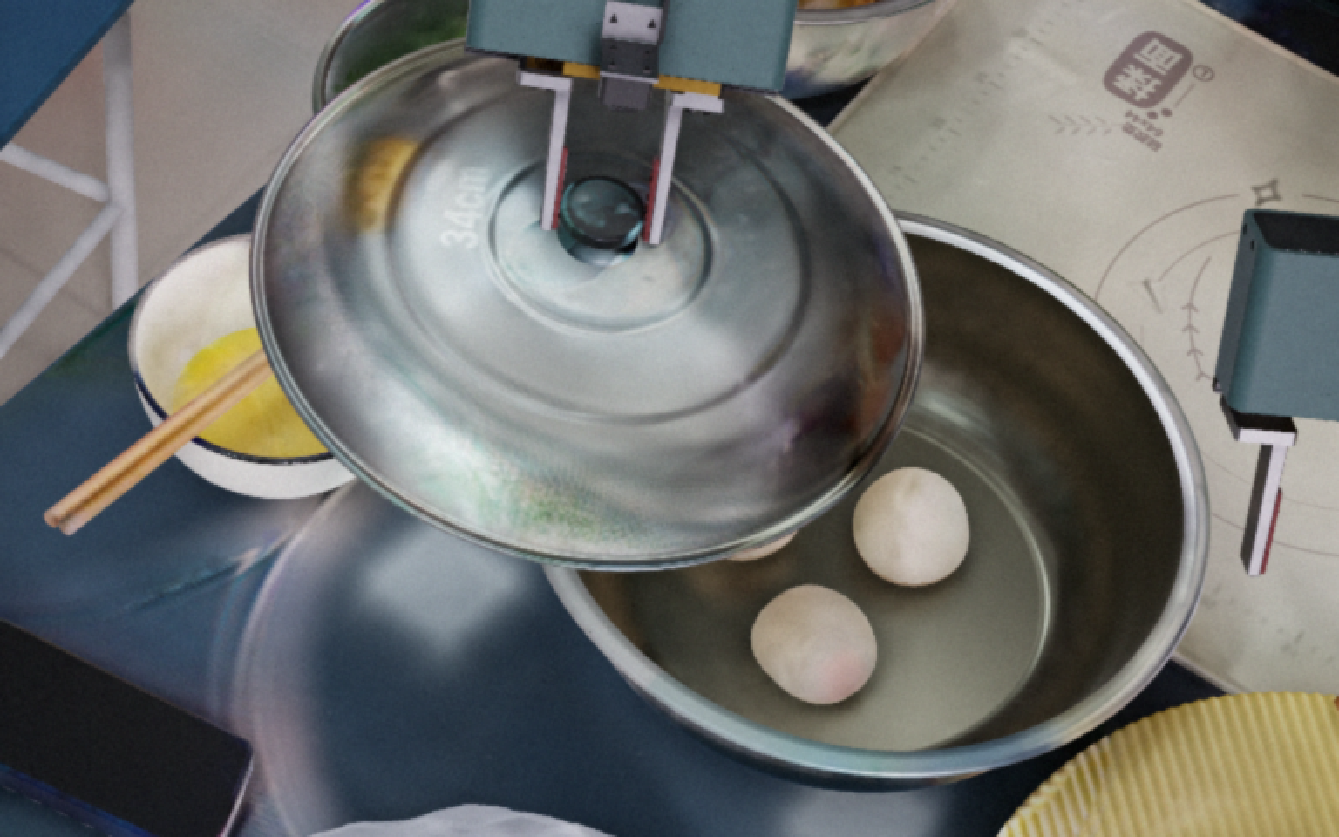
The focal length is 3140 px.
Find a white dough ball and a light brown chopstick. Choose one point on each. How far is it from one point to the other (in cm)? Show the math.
White dough ball: pixel (825, 633), depth: about 157.0 cm
Light brown chopstick: pixel (163, 429), depth: about 153.7 cm
Offset across the image: about 34.2 cm
Depth offset = 157.0 - 153.7 = 3.3 cm
Straight-line distance = sqrt(offset across the image^2 + depth offset^2) = sqrt(34.2^2 + 3.3^2) = 34.4 cm
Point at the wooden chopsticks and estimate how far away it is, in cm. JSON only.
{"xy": [163, 449], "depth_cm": 153.0}
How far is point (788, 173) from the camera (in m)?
1.574
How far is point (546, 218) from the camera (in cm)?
149.9
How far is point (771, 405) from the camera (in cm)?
148.9
